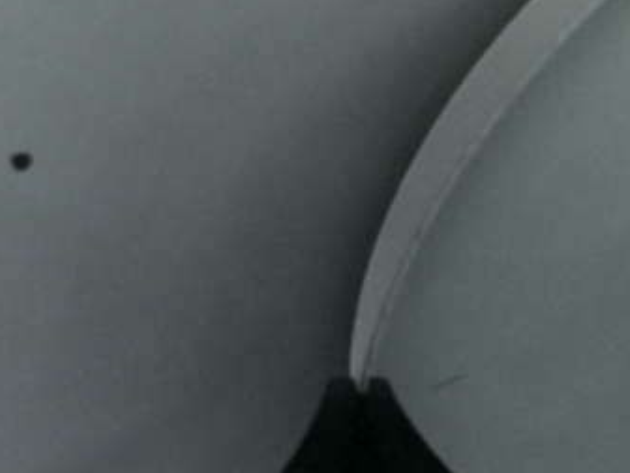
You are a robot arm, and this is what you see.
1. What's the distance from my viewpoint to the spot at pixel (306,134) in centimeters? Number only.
16.8
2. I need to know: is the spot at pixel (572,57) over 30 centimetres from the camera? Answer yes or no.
no
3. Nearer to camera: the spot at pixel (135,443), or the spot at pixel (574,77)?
spot at pixel (574,77)
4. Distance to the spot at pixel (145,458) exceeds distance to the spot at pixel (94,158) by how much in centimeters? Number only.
3.1
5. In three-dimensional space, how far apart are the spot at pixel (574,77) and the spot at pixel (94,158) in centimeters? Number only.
7.1
